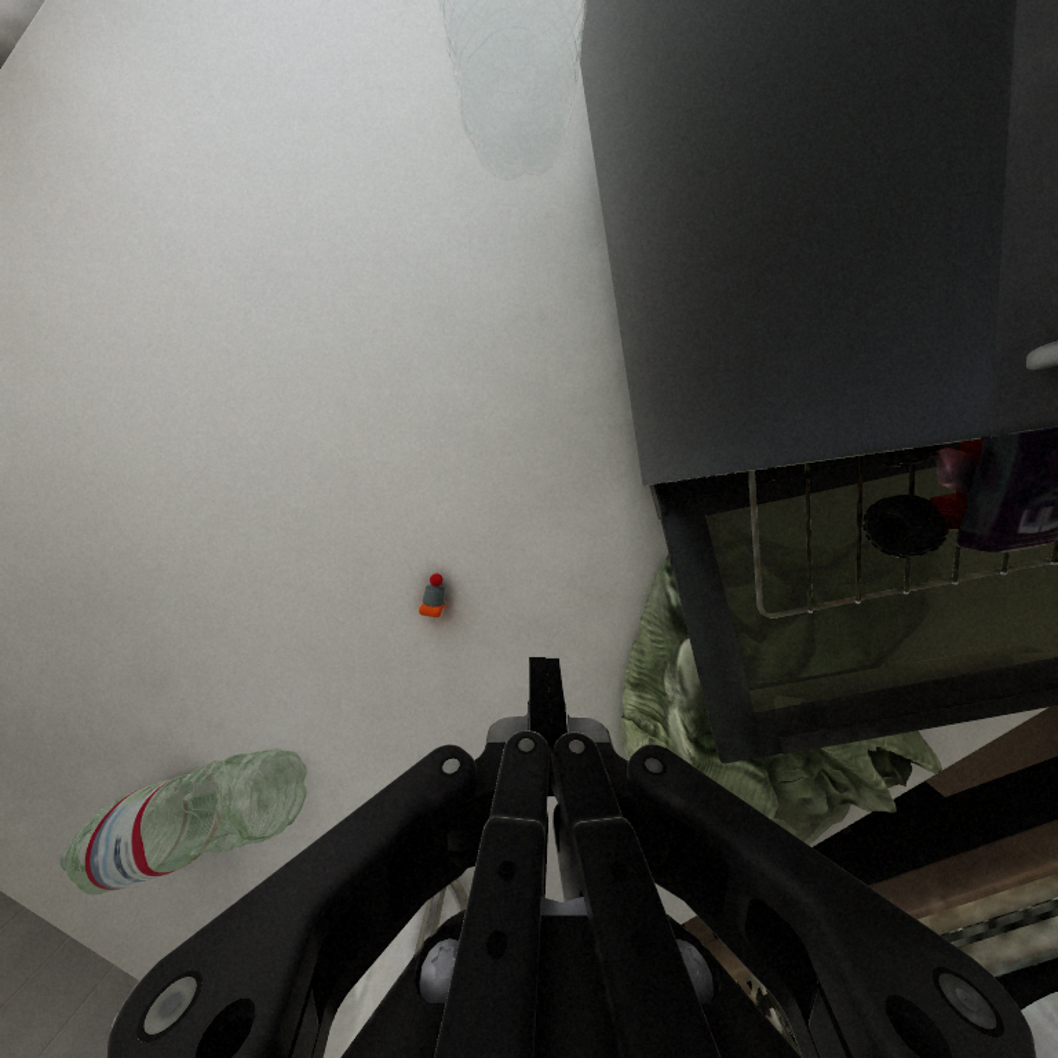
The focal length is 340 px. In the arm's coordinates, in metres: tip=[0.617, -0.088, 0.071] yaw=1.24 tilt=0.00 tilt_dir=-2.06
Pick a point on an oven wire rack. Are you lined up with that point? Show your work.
Oven wire rack: pixel (1050, 561)
Where the gripper would land: (537, 574)
Gap right in the picture ~ 0.252 m
Gap up in the picture ~ 0.037 m
Picture right, in the arm's axes = (cos(yaw), sin(yaw)) = (cos(1.24), sin(1.24)) = (0.325, 0.946)
Picture up, in the arm's axes = (-sin(yaw), cos(yaw)) = (-0.946, 0.325)
Move = gap right * picture right + gap up * picture up = 0.252 * (0.325, 0.946) + 0.037 * (-0.946, 0.325) = (0.047, 0.250) m
Goal = tip + move = (0.617, -0.088) + (0.047, 0.250) = (0.664, 0.162) m
Distance to move = sqrt(0.047**2 + 0.250**2) = 0.254 m
Lined up (within 0.02 m)? 0.254 >= 0.02, so no
